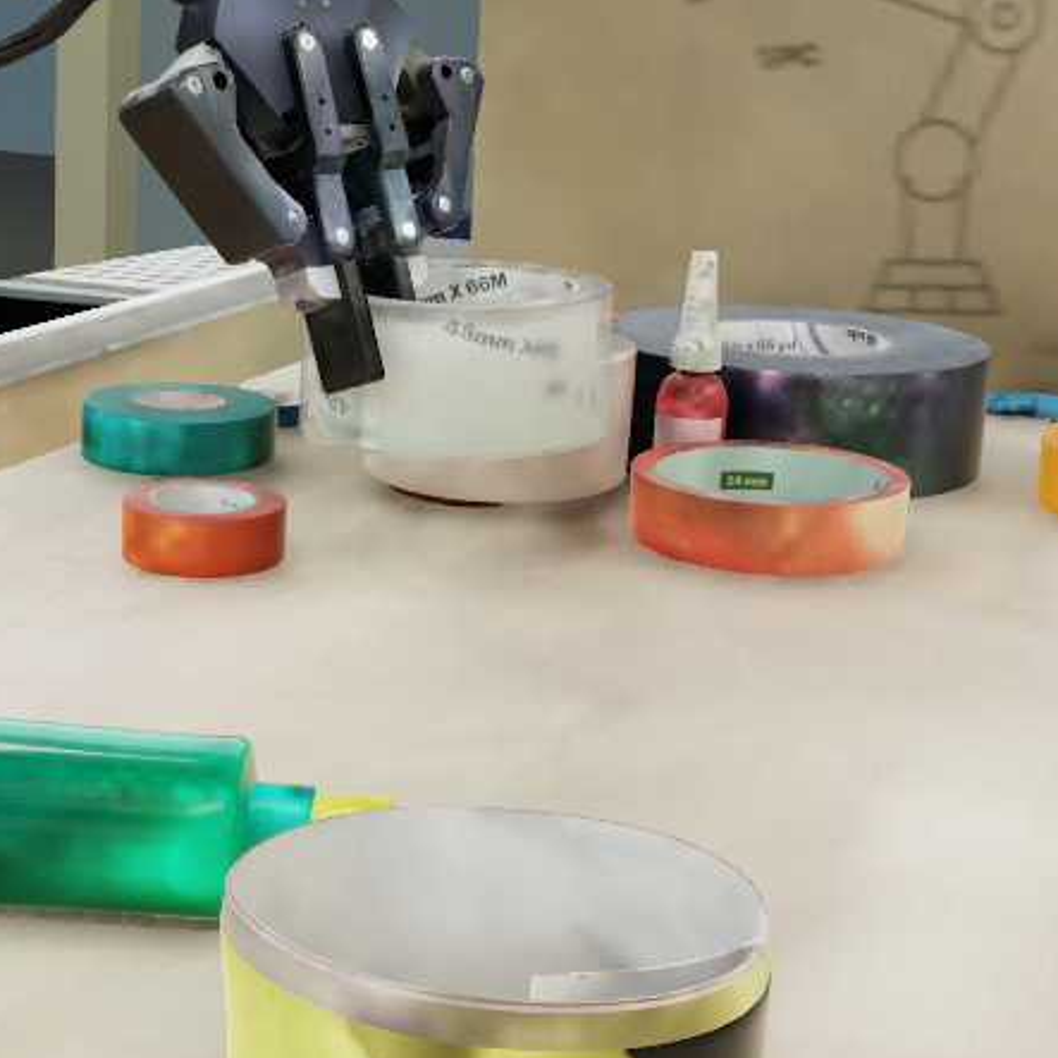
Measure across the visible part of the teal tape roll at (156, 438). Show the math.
Physical size ≈ 7.2 cm
Edge pixels: (81, 429), (277, 429)
Apparent size = 277 - 81 = 196 px
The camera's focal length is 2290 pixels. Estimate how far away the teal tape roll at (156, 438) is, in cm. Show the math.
Depth = focal length · physical size / apparent size = 2290 · 7.2 / 196 = 84.1 cm
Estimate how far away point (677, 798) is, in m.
0.548
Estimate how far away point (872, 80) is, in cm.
101.8
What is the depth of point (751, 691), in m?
0.627
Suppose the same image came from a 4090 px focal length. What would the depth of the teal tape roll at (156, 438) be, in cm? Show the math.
Depth = focal length · physical size / apparent size = 4090 · 7.2 / 196 = 150.2 cm
